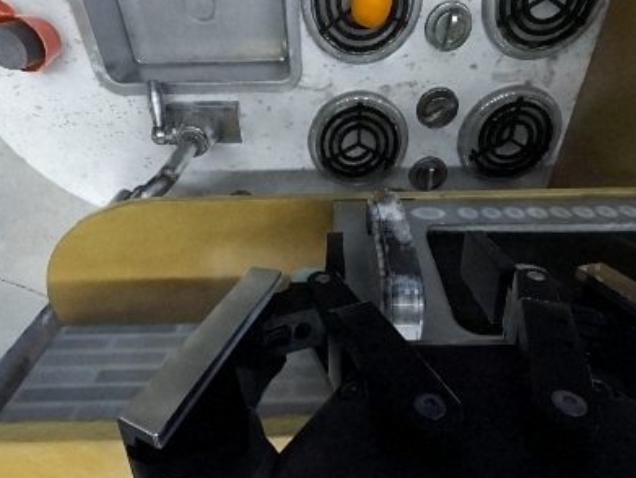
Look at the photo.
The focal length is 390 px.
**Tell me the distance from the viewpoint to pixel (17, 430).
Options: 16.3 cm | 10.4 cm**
16.3 cm

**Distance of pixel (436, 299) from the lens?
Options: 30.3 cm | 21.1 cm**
21.1 cm

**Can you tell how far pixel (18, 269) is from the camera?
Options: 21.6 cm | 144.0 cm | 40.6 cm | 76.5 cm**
144.0 cm

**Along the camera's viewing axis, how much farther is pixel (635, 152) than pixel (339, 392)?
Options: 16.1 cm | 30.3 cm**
30.3 cm

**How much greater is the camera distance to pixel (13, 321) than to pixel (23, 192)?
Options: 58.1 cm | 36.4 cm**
36.4 cm

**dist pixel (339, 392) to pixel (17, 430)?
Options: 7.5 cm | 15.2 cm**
15.2 cm

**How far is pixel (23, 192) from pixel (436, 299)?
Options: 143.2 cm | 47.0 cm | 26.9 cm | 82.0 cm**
143.2 cm

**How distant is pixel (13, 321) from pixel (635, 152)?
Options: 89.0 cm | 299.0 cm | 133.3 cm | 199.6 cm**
199.6 cm

